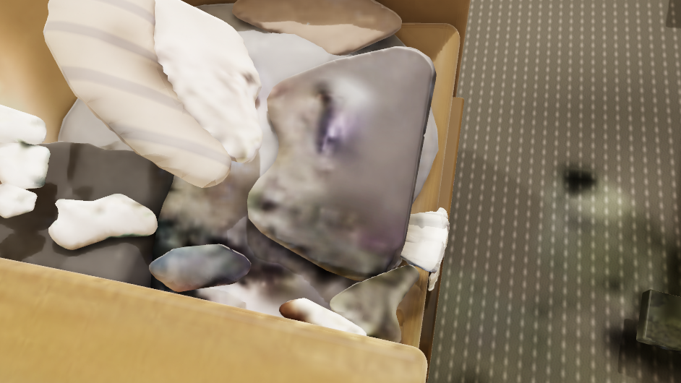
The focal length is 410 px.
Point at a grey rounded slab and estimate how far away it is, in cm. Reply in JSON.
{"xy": [348, 192], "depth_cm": 44.6}
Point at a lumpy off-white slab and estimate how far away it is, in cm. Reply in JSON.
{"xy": [195, 35], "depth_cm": 44.4}
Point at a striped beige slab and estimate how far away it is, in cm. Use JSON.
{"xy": [126, 84], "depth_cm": 38.3}
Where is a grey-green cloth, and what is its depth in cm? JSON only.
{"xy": [373, 300], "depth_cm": 38.7}
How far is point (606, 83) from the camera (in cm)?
100.1
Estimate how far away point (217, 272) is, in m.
0.402
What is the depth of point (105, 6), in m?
0.394
